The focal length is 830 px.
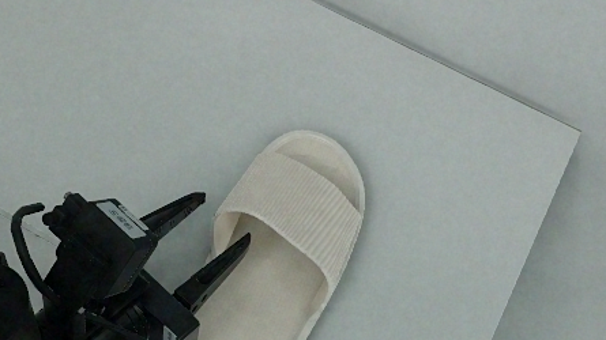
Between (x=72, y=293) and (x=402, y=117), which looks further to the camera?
(x=402, y=117)

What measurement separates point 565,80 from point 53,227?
1.415 ft

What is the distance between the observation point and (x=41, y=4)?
0.735 meters

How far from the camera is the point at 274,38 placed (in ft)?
2.431

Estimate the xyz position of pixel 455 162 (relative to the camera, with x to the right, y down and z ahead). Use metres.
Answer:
(0.128, -0.006, 0.687)

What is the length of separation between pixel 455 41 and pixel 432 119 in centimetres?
7.3

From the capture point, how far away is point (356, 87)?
0.720m

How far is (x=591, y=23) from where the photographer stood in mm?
630

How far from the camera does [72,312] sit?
0.461 metres

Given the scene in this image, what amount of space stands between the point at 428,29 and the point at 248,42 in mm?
160

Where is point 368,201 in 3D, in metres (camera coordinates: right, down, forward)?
(0.052, 0.025, 0.658)

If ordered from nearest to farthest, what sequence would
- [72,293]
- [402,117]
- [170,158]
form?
[72,293] → [170,158] → [402,117]

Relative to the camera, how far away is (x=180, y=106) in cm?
69.0

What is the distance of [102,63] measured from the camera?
707 millimetres

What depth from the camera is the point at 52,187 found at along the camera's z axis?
25.14 inches

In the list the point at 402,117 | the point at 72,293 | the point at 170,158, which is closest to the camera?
the point at 72,293

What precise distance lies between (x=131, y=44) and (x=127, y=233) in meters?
0.305

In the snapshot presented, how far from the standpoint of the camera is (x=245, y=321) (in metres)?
0.586

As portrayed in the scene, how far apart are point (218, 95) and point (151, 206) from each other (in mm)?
117

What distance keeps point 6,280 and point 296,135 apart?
0.281 m

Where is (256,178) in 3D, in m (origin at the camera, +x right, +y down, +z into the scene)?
(-0.033, 0.006, 0.602)

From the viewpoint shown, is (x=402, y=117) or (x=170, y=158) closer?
(x=170, y=158)
